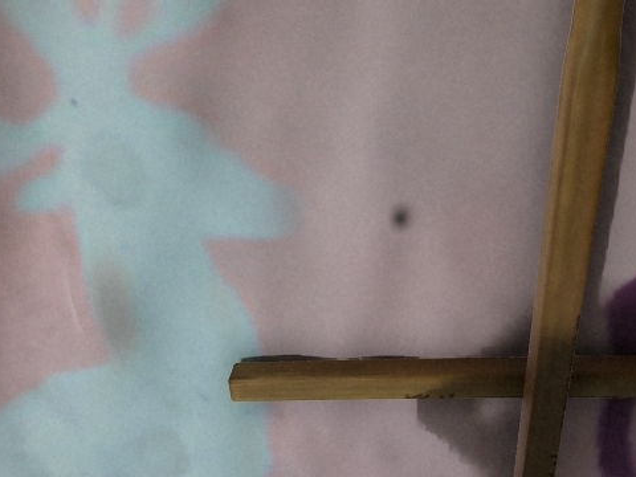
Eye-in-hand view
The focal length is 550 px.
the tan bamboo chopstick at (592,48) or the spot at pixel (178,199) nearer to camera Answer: tan bamboo chopstick at (592,48)
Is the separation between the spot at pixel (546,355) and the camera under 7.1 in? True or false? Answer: True
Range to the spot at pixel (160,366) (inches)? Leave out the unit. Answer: 5.2
